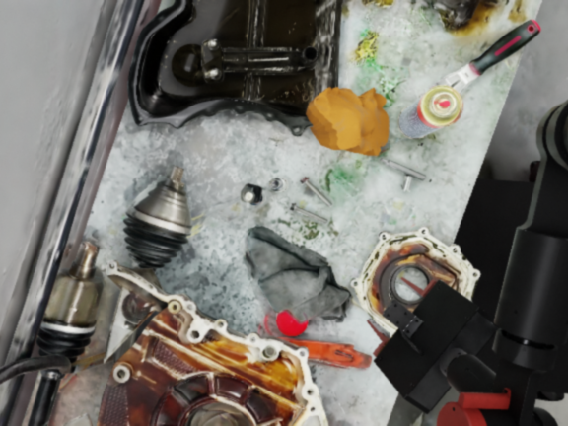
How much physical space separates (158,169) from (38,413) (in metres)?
0.44

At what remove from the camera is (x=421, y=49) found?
85.9 centimetres

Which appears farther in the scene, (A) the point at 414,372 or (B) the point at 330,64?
(B) the point at 330,64

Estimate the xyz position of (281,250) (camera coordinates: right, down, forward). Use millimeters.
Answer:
(-4, 62, 860)

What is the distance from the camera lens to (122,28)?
2.309 feet

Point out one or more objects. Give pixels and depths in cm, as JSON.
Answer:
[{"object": "wall pipe", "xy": [79, 162], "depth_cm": 71.1}, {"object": "orange rag", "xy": [366, 129], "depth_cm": 78.8}, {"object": "black engine component", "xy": [214, 59], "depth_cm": 81.9}, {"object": "stained metal housing", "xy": [257, 374], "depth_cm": 75.4}, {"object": "grey rag", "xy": [307, 278], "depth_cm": 83.1}, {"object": "drive shaft joint", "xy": [166, 217], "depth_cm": 78.2}]

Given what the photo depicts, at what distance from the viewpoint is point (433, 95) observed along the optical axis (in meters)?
0.70

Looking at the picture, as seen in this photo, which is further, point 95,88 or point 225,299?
point 225,299

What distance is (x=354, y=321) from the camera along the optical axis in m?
0.88

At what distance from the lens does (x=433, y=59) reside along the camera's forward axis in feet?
2.82

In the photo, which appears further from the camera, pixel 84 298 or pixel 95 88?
pixel 84 298

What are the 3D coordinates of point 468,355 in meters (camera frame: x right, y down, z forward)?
(0.208, 0.161, 0.604)

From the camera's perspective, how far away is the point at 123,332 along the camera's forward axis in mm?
766

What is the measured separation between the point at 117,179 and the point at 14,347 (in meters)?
0.30

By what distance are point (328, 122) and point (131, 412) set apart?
50.7 centimetres

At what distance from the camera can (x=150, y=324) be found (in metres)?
0.75

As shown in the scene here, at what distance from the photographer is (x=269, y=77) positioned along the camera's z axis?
85.6 centimetres

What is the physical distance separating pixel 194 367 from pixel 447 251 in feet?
1.42
